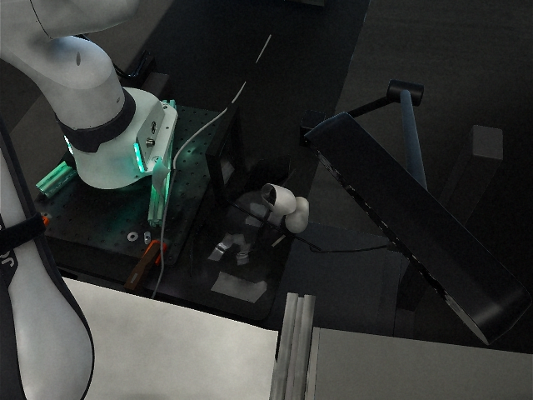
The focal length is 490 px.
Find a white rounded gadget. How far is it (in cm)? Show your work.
Pixel: (299, 220)
Edge pixels: (267, 184), (307, 224)
Span in pixels = √((307 − 267)² + (224 − 184)²) = 57 px
Physical span ≈ 9.9 cm
Distance = focal length × physical span ÷ span in pixels = 490 × 9.9 ÷ 57 = 85.1 cm
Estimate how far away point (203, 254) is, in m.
0.851
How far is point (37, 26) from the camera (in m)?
0.609
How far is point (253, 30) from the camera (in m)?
1.192
